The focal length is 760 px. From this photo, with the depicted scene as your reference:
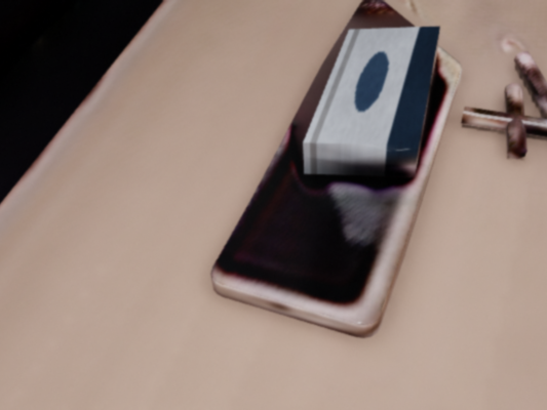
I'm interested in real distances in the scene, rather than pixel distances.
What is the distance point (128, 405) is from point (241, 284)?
0.067m

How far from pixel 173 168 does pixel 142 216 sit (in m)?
0.036

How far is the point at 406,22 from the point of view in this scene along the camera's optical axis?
1.497 feet

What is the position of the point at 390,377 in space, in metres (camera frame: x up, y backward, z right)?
(-0.068, -0.298, 0.046)

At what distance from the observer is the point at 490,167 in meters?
0.378

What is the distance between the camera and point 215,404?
294 mm

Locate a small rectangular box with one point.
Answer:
(366, 87)

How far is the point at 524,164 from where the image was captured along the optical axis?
378 millimetres

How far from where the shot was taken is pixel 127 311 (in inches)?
12.92

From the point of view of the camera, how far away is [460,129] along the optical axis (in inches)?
15.70

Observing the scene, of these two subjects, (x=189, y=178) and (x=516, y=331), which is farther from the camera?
(x=189, y=178)

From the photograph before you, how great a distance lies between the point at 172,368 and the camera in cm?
30.7

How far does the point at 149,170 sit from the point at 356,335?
5.69 inches

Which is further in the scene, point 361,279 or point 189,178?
point 189,178

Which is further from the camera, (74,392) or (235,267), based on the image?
(235,267)

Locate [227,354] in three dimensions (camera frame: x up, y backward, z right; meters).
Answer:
(-0.061, -0.310, -0.019)

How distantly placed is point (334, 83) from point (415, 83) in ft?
0.133

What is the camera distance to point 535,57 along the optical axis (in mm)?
439
